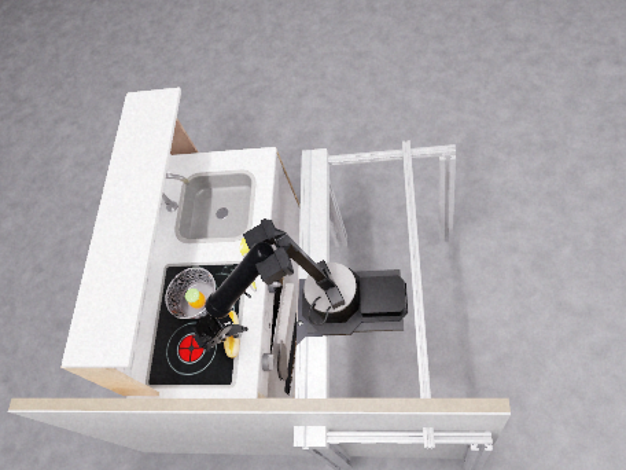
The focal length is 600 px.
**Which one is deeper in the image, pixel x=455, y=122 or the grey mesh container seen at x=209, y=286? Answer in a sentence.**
Pixel x=455, y=122 is farther.

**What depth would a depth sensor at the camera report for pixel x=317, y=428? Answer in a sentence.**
I'd estimate 1.25 metres.

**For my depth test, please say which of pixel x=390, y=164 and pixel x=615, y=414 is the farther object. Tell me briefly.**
pixel x=390, y=164

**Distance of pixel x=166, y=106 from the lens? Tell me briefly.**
Approximately 1.35 metres.

